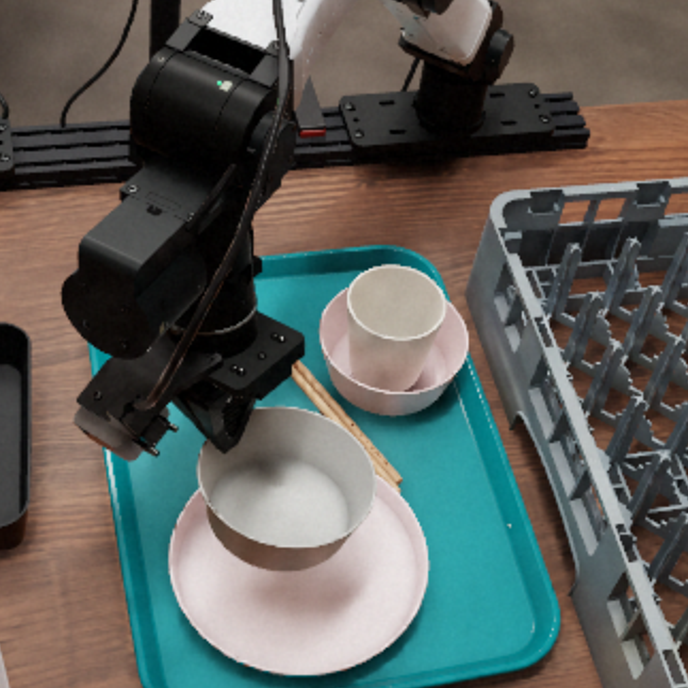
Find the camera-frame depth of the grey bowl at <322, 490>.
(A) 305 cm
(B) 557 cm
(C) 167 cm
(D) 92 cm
D
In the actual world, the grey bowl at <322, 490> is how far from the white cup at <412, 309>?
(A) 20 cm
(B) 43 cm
A
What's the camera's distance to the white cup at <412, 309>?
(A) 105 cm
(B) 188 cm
A
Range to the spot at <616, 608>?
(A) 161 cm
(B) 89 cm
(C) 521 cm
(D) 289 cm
B
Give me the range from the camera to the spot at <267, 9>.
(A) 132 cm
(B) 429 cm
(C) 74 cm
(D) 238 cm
C
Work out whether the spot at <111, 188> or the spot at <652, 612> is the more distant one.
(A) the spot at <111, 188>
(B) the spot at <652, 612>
A
